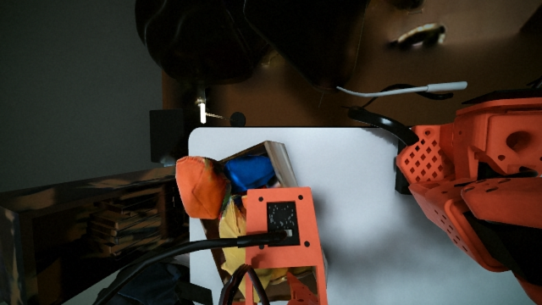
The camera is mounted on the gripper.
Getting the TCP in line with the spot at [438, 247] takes 21.4 centimeters right and 1.1 centimeters up.
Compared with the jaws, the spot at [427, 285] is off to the right.
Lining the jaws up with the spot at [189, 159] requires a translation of 10.7 centimeters left and 12.3 centimeters up.
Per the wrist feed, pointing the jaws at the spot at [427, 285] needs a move down.
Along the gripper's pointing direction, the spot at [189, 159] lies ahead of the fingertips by 2.4 centimeters.
